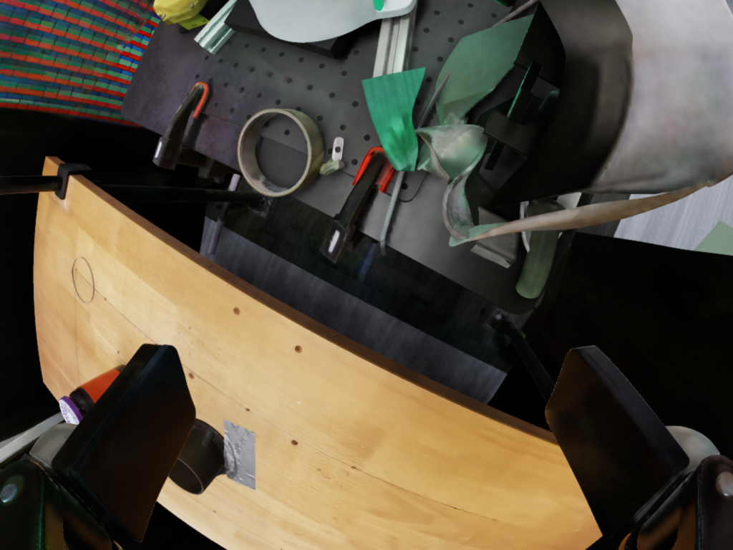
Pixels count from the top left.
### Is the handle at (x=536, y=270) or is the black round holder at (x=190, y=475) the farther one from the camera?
black round holder

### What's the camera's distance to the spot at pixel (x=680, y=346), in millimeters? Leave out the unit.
379

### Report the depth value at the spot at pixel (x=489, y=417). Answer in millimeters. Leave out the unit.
299

